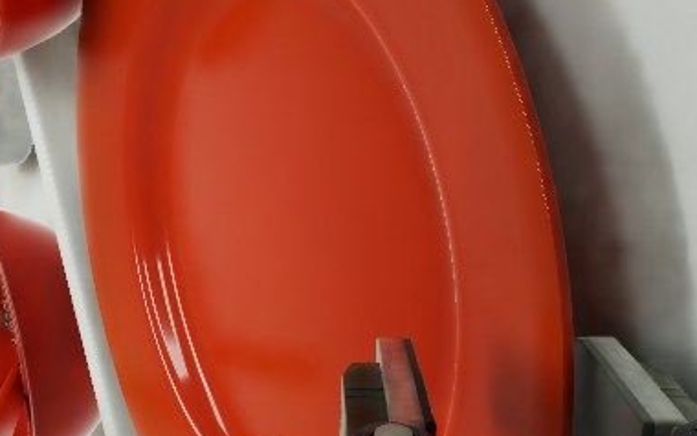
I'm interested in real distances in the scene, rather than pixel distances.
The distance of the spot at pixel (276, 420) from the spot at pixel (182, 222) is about 85 mm.
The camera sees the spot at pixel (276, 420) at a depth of 284 mm.
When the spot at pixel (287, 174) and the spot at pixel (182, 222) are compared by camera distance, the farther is the spot at pixel (182, 222).
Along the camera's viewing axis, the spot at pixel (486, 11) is 154 mm out.
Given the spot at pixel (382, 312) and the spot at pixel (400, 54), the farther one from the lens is the spot at pixel (382, 312).
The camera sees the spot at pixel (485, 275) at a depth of 171 mm.
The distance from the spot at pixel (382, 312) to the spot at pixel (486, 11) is 96 mm.
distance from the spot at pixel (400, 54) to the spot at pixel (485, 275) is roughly 51 mm
